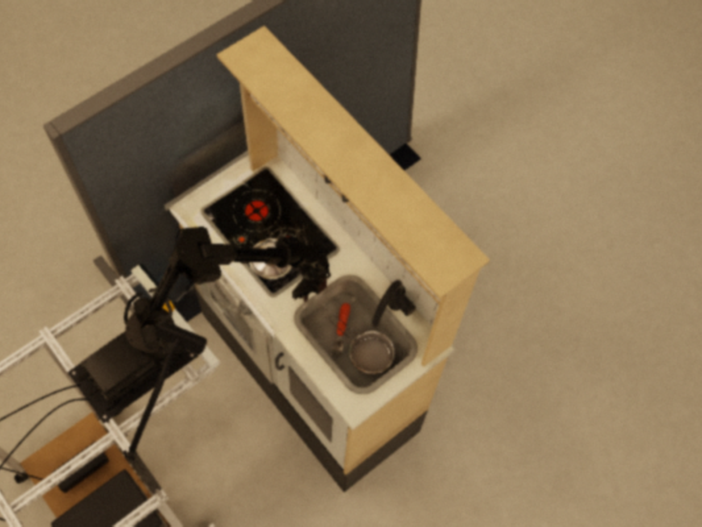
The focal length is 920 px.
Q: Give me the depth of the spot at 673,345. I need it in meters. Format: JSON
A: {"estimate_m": 2.72}
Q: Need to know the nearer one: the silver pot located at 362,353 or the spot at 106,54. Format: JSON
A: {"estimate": "silver pot located at 362,353"}
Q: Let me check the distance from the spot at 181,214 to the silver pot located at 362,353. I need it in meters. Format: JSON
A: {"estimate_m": 0.52}
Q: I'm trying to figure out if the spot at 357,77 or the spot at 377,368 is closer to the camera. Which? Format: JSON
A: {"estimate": "spot at 377,368"}
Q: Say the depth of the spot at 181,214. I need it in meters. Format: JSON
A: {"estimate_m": 2.09}
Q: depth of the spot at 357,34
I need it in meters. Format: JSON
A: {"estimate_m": 2.37}
